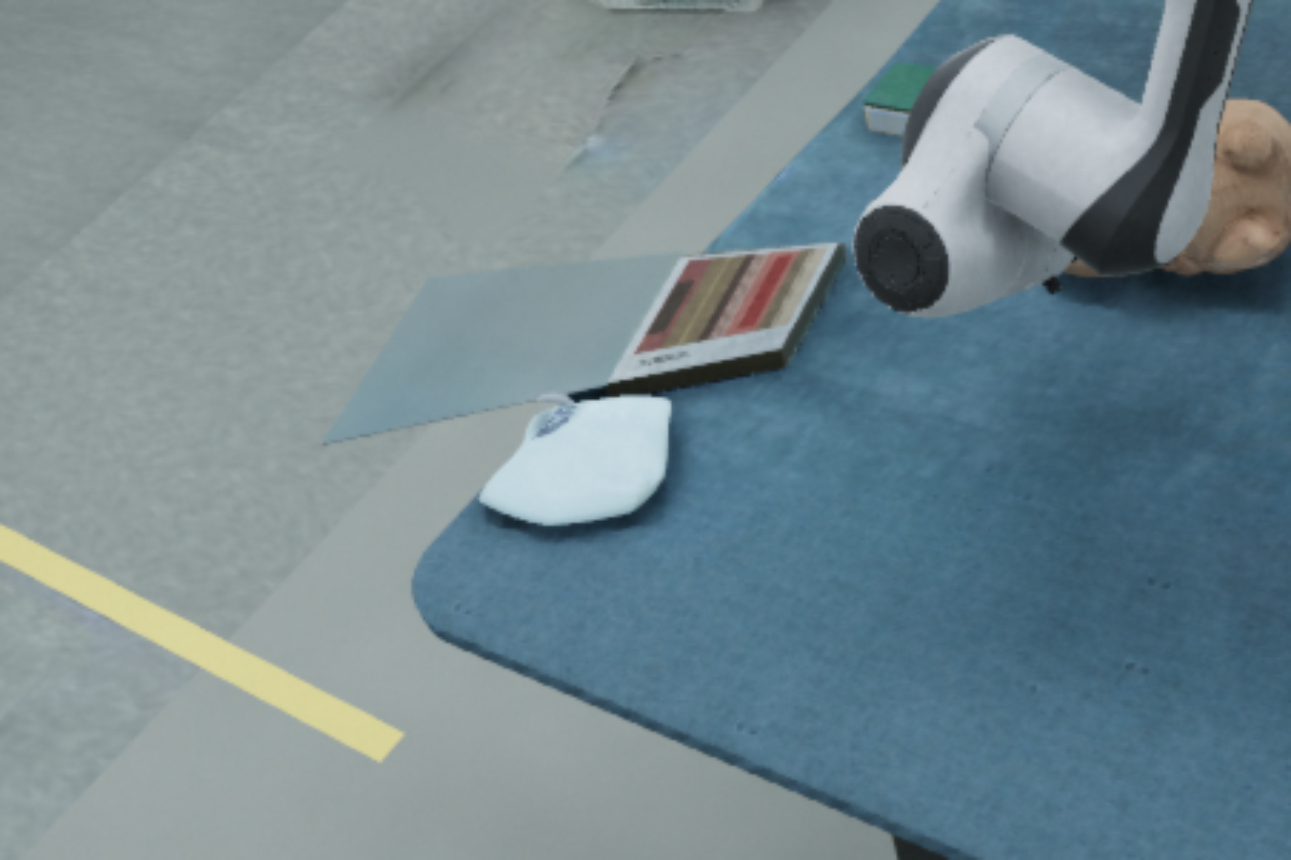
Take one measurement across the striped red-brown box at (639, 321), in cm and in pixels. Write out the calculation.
Real span ≈ 39.5 cm
Endpoints: (374, 361), (828, 293)
Span in pixels = √((828 − 374)² + (361 − 293)²) = 459 px
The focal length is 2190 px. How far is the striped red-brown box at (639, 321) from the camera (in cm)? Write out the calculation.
Depth = focal length × real span / span in pixels = 2190 × 39.5 / 459 = 188.5 cm
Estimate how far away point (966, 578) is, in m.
1.564
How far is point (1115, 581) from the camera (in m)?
1.526
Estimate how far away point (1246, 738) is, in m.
1.399
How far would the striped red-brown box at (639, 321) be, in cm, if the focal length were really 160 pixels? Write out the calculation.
Depth = focal length × real span / span in pixels = 160 × 39.5 / 459 = 13.8 cm
